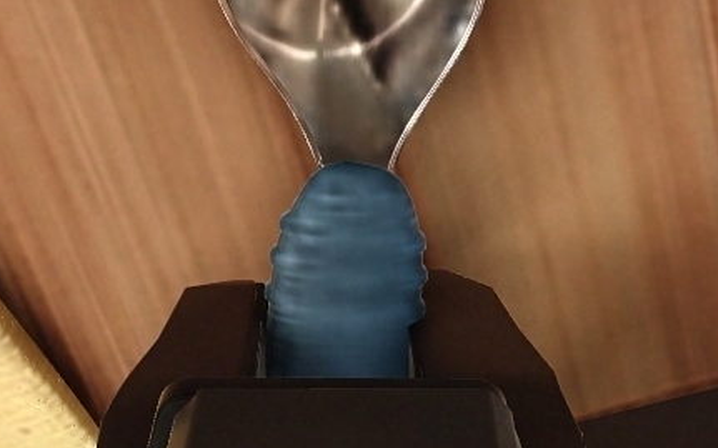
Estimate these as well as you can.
Input: Let me know the depth of pixel (377, 184). Answer in cm. Answer in JSON.
Output: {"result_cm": 15.5}
Input: How far is pixel (438, 398) from where the picture was taken? Answer in cm. Answer in JSON.
Output: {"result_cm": 10.3}
Input: How far away from the viewer does pixel (265, 7) sit? Answer in cm. Answer in JSON.
Output: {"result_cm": 15.5}
Input: Estimate depth: pixel (452, 318). Answer in cm. Answer in JSON.
Output: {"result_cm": 16.2}
